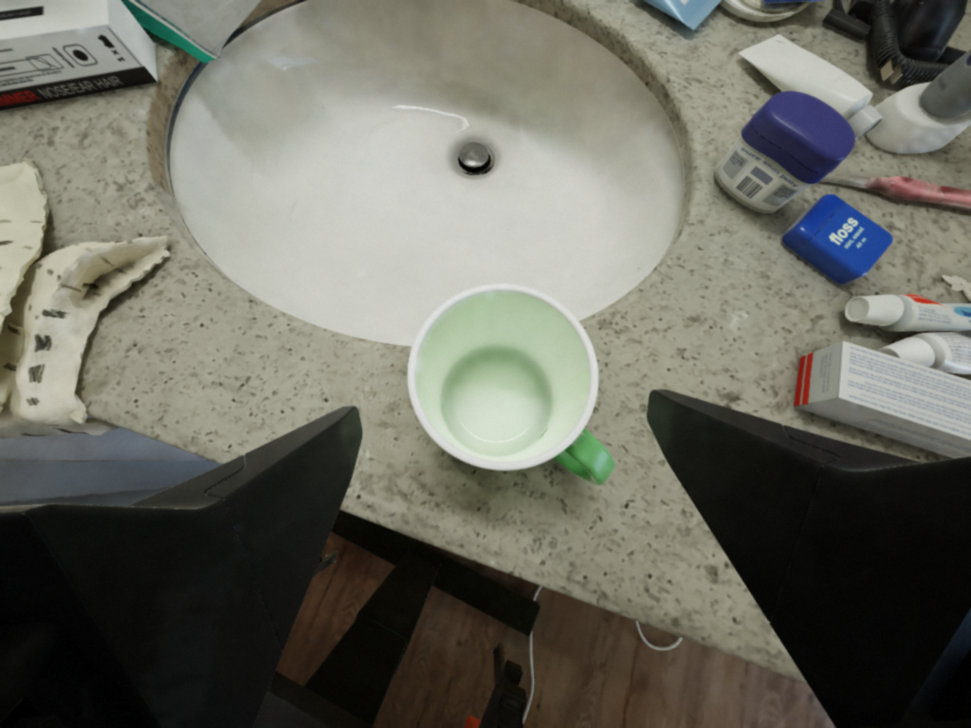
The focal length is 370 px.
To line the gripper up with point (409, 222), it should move 80 millimeters left and 53 millimeters up.
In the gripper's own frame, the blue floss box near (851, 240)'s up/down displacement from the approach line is 43 millimeters up.
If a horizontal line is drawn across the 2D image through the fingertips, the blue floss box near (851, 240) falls above it.
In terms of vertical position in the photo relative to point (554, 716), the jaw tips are further up.
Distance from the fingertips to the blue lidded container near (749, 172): 257 millimeters.
